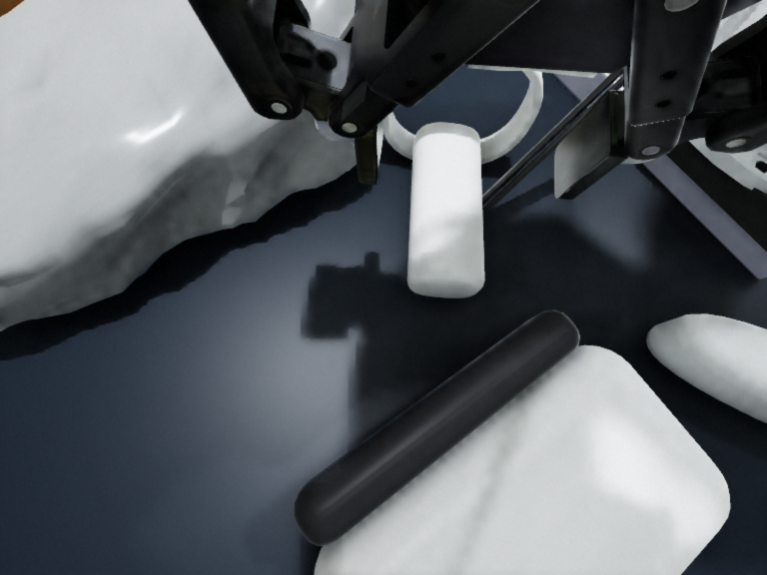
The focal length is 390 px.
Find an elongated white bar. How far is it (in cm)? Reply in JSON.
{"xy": [729, 362], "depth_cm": 19.5}
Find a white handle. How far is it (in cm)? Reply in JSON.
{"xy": [450, 239], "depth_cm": 20.6}
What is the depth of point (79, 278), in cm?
17.4
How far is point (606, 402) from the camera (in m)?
0.17
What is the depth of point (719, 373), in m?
0.20
